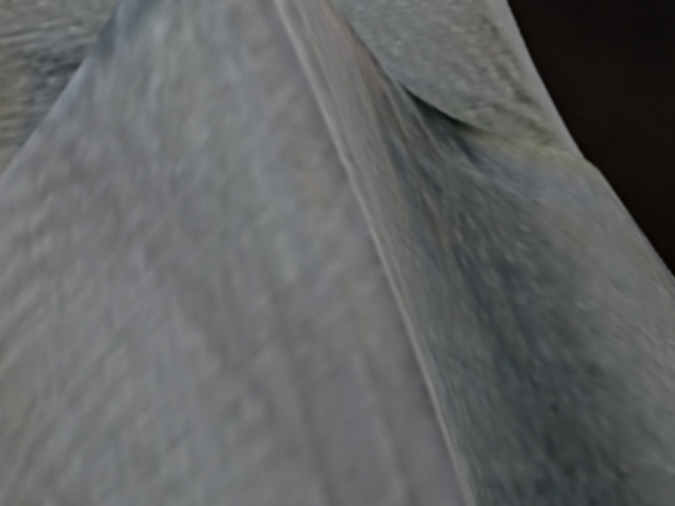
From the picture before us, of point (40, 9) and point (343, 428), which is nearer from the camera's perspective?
point (343, 428)

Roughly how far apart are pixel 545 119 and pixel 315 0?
0.068 m

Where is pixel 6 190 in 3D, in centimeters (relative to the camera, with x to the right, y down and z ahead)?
(-3.5, -0.7, 9.2)

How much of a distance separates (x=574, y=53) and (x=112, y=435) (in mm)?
130

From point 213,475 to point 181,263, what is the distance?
17 mm

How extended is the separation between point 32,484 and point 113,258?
0.021 meters

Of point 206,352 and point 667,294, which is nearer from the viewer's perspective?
point 206,352

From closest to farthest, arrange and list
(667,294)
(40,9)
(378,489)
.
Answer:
(378,489) → (667,294) → (40,9)

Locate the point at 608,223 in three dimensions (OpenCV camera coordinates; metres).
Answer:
(0.031, -0.004, 0.110)

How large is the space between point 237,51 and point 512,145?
0.050 metres

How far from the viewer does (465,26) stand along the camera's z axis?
151mm

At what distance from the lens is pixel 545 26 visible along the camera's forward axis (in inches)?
7.10

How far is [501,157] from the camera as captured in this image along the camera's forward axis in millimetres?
107

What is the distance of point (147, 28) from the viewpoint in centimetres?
7.7

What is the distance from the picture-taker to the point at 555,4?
0.185 m

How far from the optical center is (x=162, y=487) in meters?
0.071

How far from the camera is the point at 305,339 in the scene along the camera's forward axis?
0.064 metres

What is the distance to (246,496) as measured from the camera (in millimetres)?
65

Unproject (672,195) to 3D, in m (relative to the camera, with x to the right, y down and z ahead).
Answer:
(0.054, -0.010, 0.153)

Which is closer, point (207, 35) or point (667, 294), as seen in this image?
point (207, 35)

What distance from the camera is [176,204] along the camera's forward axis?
7.3cm

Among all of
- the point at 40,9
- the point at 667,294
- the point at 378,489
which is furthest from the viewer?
the point at 40,9
